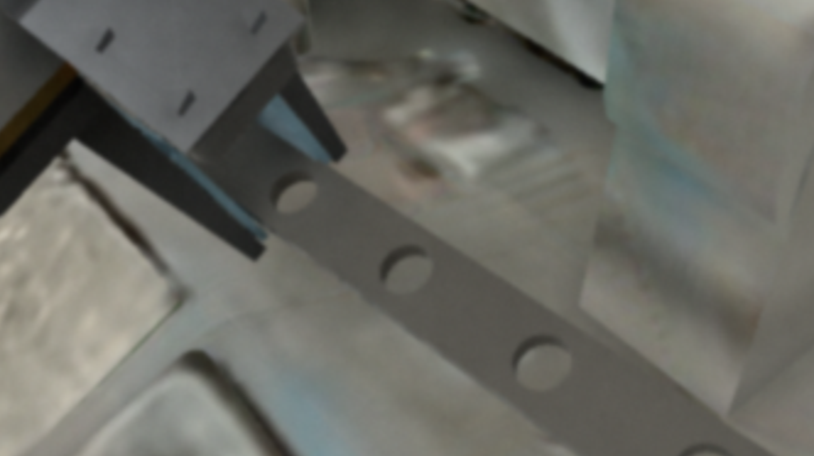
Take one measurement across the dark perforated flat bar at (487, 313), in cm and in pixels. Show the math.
Real size ≈ 2.0 cm
Opposite edges: (453, 365), (509, 282)
Apparent size = sqrt((509 - 453)^2 + (365 - 282)^2) = 100 px
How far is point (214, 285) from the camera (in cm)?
26.3
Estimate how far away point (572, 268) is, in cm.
26.5
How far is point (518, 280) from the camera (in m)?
0.262
